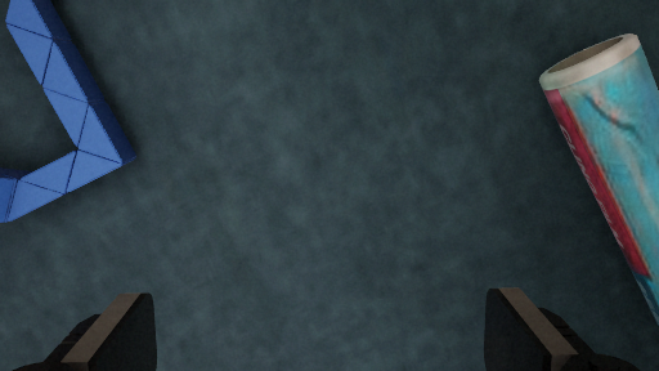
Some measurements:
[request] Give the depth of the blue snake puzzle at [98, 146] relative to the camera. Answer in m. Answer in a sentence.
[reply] Along the camera's viewing axis, the blue snake puzzle at [98, 146] is 0.302 m out.
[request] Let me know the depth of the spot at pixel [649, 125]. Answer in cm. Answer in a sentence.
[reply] The depth of the spot at pixel [649, 125] is 28.1 cm.
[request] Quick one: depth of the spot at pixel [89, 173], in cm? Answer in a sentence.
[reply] Seen from the camera, the spot at pixel [89, 173] lies at a depth of 30.5 cm.
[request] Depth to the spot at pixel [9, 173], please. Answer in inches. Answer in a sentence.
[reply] From where the picture was taken, the spot at pixel [9, 173] is about 12.2 in away.
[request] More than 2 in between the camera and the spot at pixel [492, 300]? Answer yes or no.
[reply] Yes
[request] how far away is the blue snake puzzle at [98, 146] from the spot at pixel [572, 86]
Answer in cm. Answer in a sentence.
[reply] Measured point to point, the spot at pixel [572, 86] and the blue snake puzzle at [98, 146] are 23.0 cm apart.
